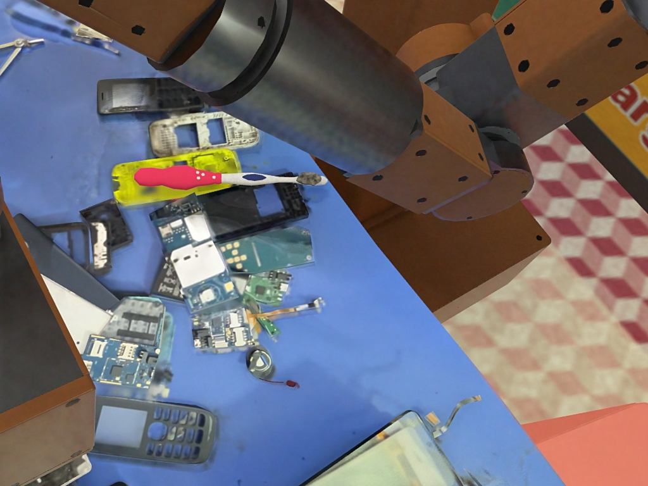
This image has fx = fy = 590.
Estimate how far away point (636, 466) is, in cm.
76.0
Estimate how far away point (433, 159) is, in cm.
28.3
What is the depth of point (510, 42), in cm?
32.3
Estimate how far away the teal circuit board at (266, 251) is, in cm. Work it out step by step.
Actual span ≈ 8.2 cm
Opposite edges: (224, 260), (311, 242)
Span in the image = √((311 − 224)² + (260 − 242)²) = 89 px
Distance from the camera = focal length × actual span / span in the image = 590 × 8.2 / 89 = 54.4 cm
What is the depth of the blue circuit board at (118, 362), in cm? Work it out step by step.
Actual span ≈ 3.4 cm
Opposite edges: (114, 384), (123, 341)
Span in the image = √((123 − 114)² + (384 − 341)²) = 44 px
Distance from the camera = focal length × actual span / span in the image = 590 × 3.4 / 44 = 45.6 cm
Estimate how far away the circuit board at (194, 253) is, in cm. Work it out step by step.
Actual span ≈ 4.3 cm
Opposite edges: (168, 265), (214, 245)
Span in the image = √((214 − 168)² + (265 − 245)²) = 50 px
Distance from the camera = focal length × actual span / span in the image = 590 × 4.3 / 50 = 50.7 cm
